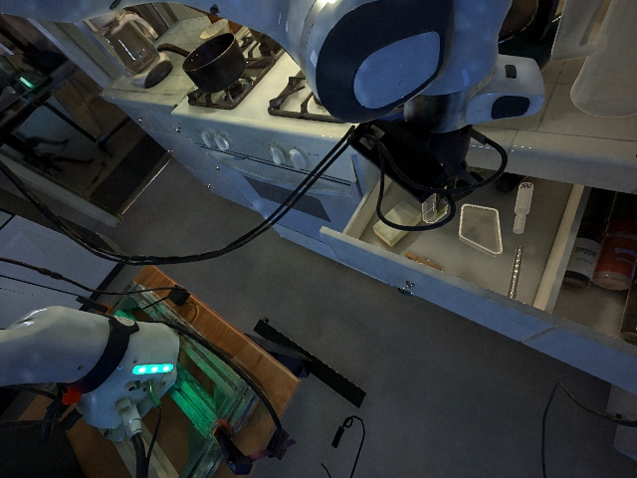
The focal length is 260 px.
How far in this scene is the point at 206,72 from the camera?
2.436 ft

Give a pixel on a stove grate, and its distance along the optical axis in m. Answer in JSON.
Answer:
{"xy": [268, 66], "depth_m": 0.826}

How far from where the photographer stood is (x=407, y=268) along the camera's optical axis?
432 mm

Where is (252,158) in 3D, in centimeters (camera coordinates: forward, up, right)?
(85.4, 26.5, -21.9)

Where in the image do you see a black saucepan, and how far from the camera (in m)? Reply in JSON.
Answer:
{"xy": [216, 73], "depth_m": 0.750}

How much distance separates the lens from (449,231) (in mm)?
562

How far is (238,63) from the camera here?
0.774 metres

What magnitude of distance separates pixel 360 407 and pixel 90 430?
0.927 metres

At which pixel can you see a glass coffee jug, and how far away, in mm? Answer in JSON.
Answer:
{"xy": [122, 41], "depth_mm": 985}

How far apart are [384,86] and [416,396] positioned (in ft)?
3.970

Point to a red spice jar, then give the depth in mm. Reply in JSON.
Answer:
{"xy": [617, 265], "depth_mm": 404}

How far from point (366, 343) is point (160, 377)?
92.0 cm

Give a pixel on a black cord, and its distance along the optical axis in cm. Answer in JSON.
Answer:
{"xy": [237, 369], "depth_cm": 46.7}

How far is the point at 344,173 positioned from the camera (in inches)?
24.54

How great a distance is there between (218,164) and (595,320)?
1.190m

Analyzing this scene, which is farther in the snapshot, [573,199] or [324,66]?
[573,199]

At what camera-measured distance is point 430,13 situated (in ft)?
0.575

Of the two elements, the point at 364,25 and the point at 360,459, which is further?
the point at 360,459

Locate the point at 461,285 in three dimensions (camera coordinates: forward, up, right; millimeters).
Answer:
(389, -70, 215)

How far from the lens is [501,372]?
1010 mm

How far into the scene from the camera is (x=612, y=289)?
0.420 metres

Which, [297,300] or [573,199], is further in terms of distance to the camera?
[297,300]
